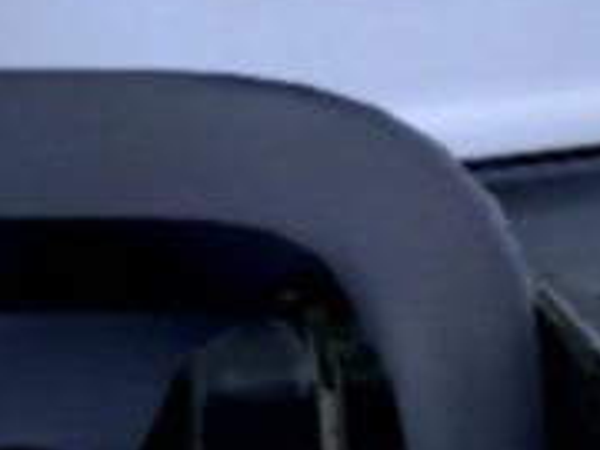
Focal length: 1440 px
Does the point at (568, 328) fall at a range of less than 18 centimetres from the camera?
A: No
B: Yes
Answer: B
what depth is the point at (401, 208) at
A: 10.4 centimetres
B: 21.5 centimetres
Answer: A
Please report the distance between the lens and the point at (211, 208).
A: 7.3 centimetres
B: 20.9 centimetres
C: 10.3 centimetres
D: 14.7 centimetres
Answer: C
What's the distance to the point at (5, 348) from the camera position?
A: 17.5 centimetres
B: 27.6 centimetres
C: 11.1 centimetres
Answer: C
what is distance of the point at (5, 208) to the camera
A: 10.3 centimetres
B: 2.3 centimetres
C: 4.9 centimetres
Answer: A
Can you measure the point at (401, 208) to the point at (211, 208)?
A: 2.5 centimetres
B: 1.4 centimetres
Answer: B
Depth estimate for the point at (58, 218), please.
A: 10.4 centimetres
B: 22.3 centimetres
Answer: A
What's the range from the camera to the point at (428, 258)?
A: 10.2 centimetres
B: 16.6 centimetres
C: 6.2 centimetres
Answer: A
